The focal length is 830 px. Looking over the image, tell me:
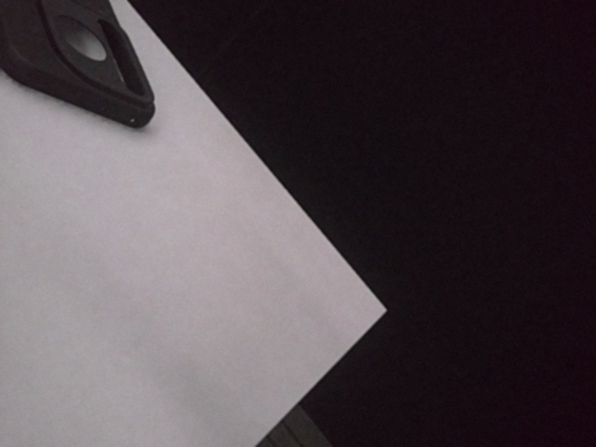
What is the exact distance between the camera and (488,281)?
1.459m

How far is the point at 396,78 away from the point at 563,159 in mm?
313

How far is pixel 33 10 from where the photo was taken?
1.162ft

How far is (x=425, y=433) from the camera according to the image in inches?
60.72

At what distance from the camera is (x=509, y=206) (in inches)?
55.48

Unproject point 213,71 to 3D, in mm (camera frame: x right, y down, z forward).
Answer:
(-158, -286, 1553)

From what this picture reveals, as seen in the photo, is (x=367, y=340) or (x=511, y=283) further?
(x=367, y=340)

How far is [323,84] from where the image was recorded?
1.498 metres

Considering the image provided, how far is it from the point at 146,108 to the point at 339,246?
3.855 feet

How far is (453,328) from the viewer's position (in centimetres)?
149.6

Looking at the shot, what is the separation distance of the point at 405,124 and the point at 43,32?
1155 mm

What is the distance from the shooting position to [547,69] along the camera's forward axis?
4.413 feet

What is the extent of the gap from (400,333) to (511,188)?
339mm

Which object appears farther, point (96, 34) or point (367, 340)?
point (367, 340)

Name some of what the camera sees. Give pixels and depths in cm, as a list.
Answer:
- black phone case (26,53): 32.6 cm

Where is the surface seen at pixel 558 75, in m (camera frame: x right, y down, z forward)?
(0.420, -0.238, 1.337)

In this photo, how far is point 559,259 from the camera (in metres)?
1.408

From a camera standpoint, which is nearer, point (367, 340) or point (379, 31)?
point (379, 31)
